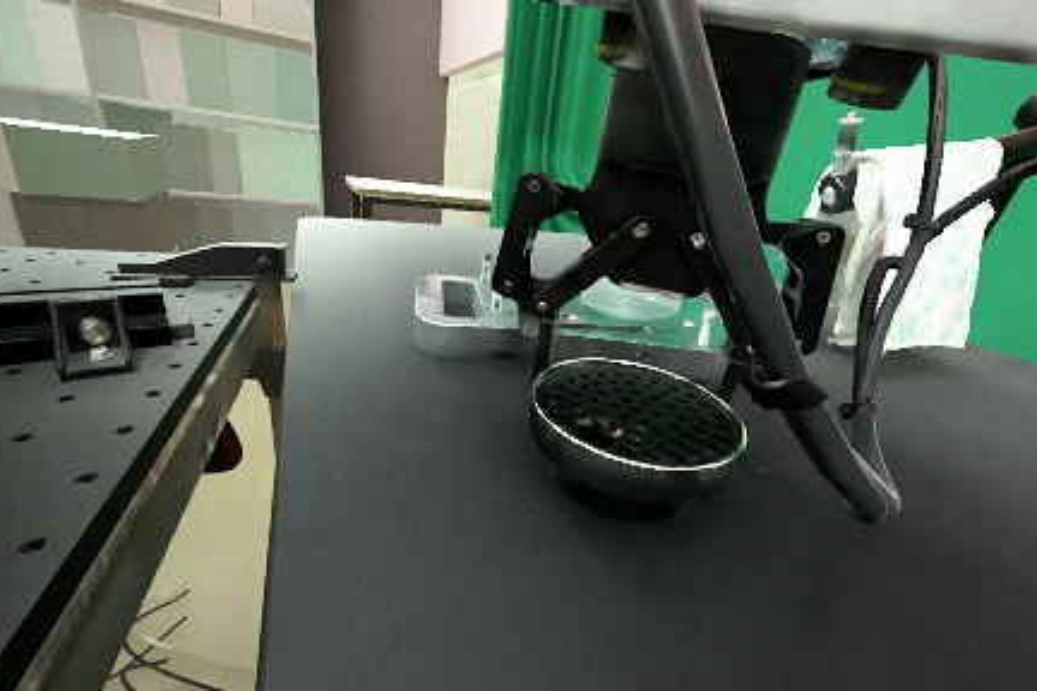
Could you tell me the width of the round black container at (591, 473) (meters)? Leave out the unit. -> 0.076
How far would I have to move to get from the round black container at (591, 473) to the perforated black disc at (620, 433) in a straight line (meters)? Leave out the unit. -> 0.022
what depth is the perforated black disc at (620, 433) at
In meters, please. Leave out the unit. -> 0.172
